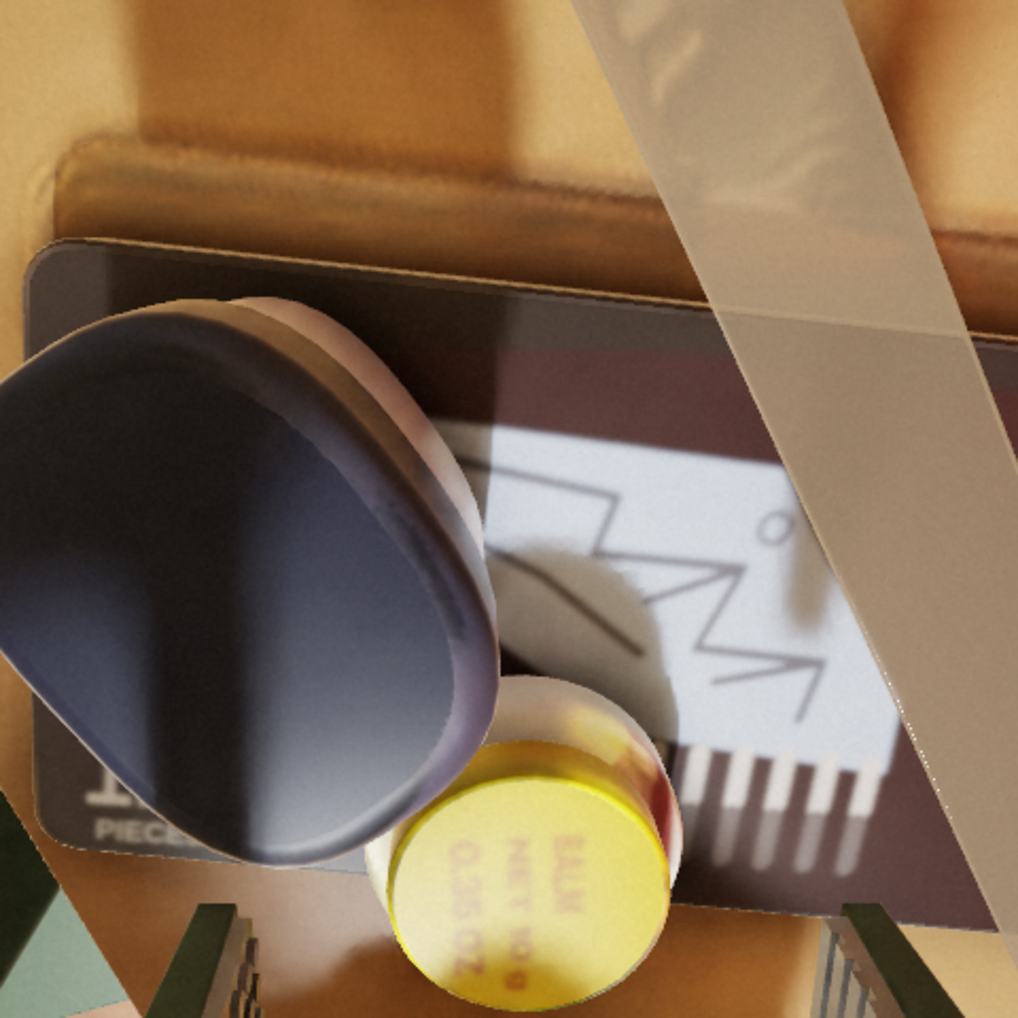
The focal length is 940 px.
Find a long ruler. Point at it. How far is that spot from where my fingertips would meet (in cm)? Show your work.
Where the fingertips would meet: at (534, 951), depth ~ 12.4 cm
Long ruler: at (773, 77), depth ~ 12.2 cm
Ahead = object depth - fingertip depth = 12.2 - 12.4 = -0.2 cm
Right of the fingertips ~ 3.1 cm
Down from the fingertips ~ -11.4 cm
Straight-line distance = sqrt(ahead**2 + right**2 + down**2) = sqrt((-0.2)**2 + 3.1**2 + (-11.4)**2) = 11.8 cm
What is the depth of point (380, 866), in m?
0.142
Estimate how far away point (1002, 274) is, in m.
0.145
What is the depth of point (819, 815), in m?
0.156
